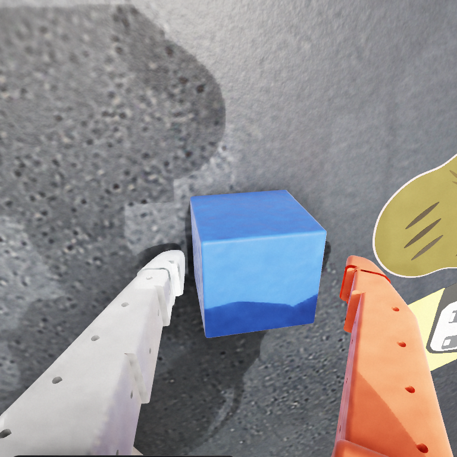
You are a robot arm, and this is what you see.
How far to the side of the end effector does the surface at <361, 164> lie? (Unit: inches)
To be in line with the surface at <361, 164>, the fingertips should slide 1.6 inches to the right.
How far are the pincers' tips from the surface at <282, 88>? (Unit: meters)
The distance from the fingertips to the surface at <282, 88> is 0.049 meters.
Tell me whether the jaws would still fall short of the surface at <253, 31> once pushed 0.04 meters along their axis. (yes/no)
no
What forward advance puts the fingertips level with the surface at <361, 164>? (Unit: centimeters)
The along-axis distance from the fingertips to the surface at <361, 164> works out to 2.1 centimeters.
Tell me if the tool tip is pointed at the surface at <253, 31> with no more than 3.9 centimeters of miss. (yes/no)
no
